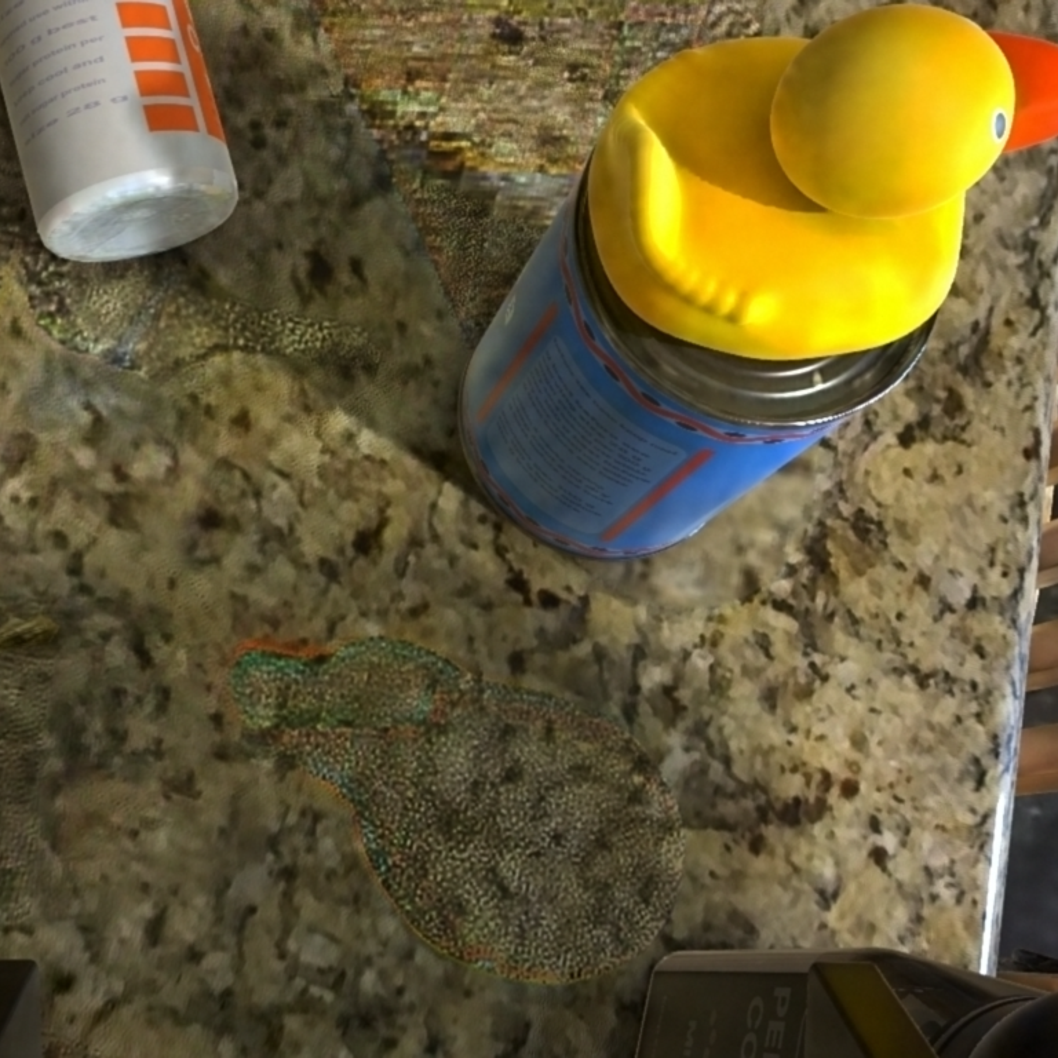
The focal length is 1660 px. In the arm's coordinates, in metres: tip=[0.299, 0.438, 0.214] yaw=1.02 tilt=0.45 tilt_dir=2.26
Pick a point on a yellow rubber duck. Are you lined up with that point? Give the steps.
Yellow rubber duck: pixel (845, 227)
Going straight down, the gripper lands at: (271, 980)
Gap right in the image ≈ 0.087 m
Gap up in the image ≈ 0.130 m
Image right, in the arm's axes = (cos(yaw), sin(yaw)) = (cos(1.02), sin(1.02)) = (0.523, 0.852)
Image up, in the arm's axes = (-sin(yaw), cos(yaw)) = (-0.852, 0.523)
Move = gap right * image right + gap up * image up = 0.087 * (0.523, 0.852) + 0.130 * (-0.852, 0.523) = (-0.065, 0.142) m
Goal = tip + move = (0.299, 0.438) + (-0.065, 0.142) = (0.234, 0.580) m
Length of the move = sqrt((-0.065)^2 + 0.142^2) = 0.156 m
Lined up (within 0.02 m)? 0.156 >= 0.02, so no
